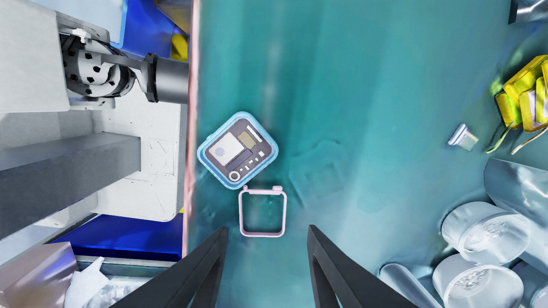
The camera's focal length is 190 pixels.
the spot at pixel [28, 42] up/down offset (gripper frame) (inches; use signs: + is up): +4.3
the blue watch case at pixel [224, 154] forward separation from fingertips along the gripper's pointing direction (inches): 1.4
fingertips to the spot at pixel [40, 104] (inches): 9.2
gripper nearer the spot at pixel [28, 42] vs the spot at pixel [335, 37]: spot at pixel [335, 37]
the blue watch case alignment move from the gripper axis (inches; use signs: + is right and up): (-1.1, +1.3)
